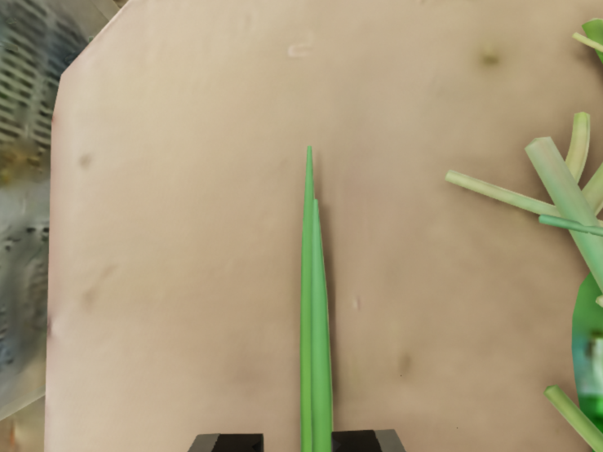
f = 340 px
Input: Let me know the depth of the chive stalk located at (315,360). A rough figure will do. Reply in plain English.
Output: In camera coordinates, the chive stalk located at (315,360) has a depth of 10 centimetres.
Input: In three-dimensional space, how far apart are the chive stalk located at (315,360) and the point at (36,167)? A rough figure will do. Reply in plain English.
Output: The distance from the chive stalk located at (315,360) to the point at (36,167) is 44 centimetres.
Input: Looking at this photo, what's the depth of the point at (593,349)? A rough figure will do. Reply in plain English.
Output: The camera sees the point at (593,349) at a depth of 9 centimetres.
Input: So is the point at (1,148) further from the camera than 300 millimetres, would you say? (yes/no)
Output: Yes.
